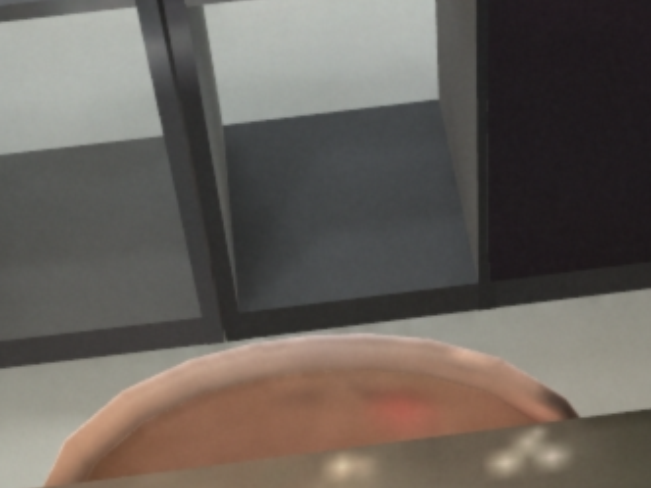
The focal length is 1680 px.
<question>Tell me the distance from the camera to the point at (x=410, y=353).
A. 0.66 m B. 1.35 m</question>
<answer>B</answer>
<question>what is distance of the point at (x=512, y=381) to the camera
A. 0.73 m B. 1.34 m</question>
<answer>B</answer>
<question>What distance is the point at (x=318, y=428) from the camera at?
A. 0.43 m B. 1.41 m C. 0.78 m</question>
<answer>B</answer>
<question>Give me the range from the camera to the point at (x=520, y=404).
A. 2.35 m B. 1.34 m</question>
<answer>B</answer>
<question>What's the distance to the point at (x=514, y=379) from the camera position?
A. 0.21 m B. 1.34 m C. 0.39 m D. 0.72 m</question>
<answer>B</answer>
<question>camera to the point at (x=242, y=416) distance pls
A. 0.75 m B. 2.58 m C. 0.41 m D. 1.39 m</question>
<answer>D</answer>
